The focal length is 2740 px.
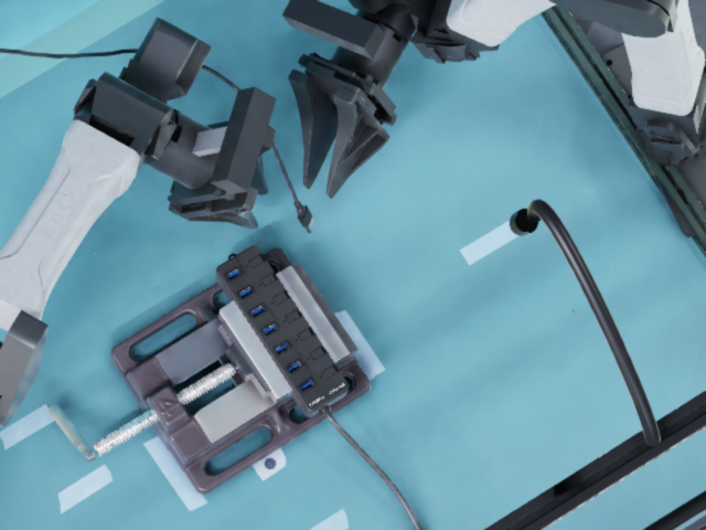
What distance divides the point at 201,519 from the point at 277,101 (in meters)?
0.415

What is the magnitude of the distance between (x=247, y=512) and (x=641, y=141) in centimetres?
52.7

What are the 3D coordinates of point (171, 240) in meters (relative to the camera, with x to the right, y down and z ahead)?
(-0.173, -0.024, 2.615)

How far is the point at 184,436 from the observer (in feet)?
8.327

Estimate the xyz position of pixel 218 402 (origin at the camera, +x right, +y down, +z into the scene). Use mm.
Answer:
(-124, 128, 2548)

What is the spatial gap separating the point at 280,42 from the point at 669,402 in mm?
512

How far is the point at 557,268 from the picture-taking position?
2643 millimetres

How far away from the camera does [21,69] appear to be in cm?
264.3

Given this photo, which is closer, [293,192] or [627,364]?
[627,364]

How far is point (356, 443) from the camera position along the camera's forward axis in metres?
2.542

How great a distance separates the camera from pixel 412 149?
8.725 feet

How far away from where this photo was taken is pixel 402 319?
8.582 feet

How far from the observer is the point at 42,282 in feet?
7.441

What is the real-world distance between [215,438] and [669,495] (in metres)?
0.434

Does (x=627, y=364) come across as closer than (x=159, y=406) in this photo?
Yes

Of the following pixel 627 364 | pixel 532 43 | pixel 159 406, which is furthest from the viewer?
pixel 532 43

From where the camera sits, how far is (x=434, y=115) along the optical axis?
2.670 metres
